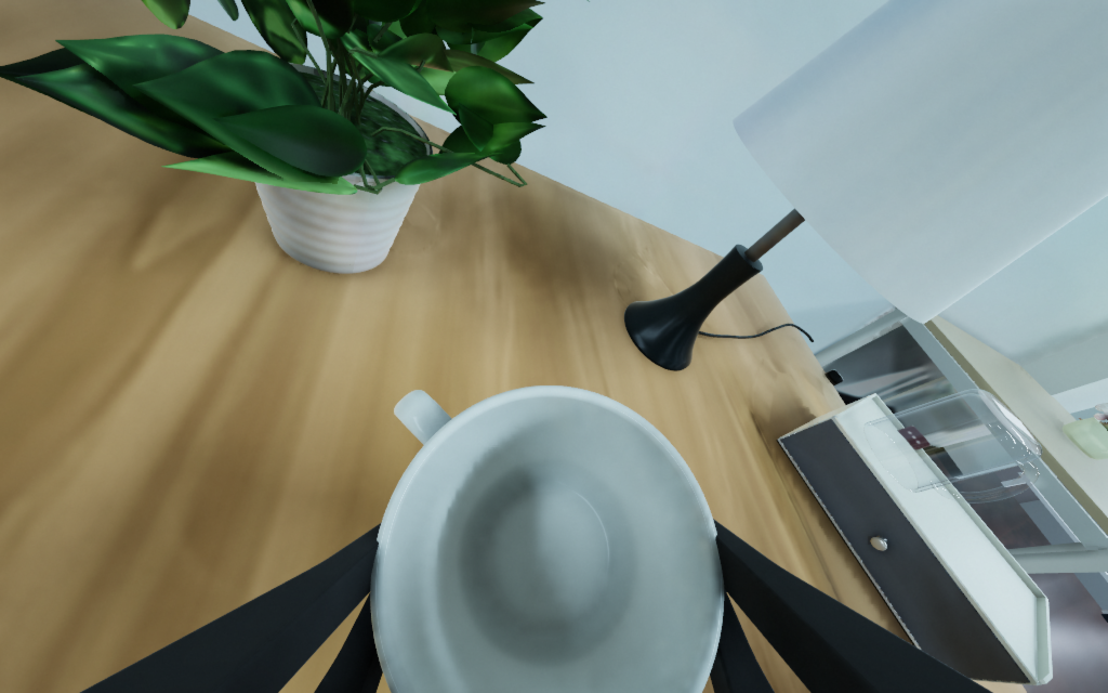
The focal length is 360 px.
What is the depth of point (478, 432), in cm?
10.6
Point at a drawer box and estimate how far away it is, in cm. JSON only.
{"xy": [962, 582], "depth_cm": 31.1}
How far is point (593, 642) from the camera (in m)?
0.122
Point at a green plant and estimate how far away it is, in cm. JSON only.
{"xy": [260, 119], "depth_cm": 14.7}
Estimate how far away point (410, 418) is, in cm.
10.6
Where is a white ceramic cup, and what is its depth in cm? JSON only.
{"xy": [554, 525], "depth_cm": 14.9}
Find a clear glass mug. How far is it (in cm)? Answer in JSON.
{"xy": [951, 441], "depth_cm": 32.3}
